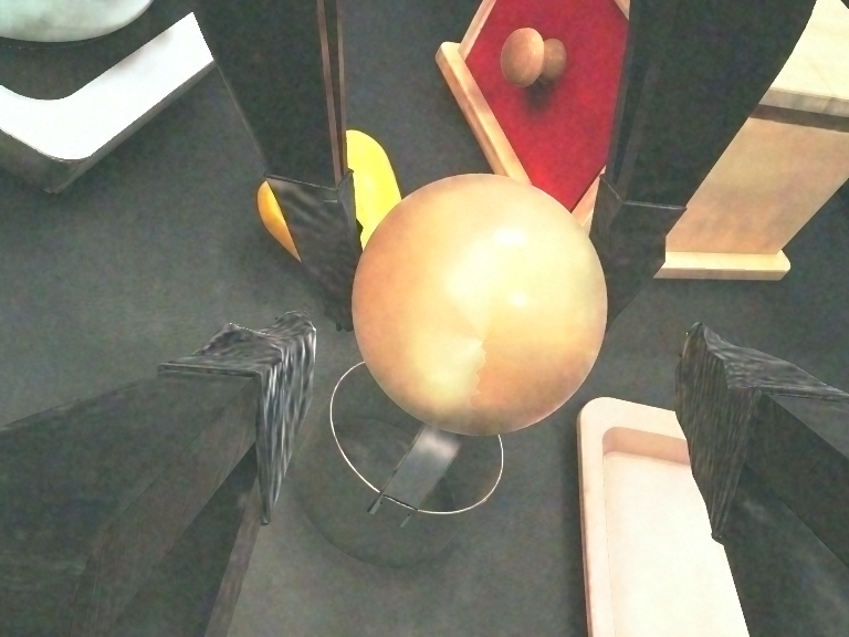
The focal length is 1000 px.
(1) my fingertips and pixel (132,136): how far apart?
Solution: Approx. 10.7 in.
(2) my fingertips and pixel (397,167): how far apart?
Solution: Approx. 11.6 in.
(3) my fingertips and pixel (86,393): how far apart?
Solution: Approx. 7.4 in.
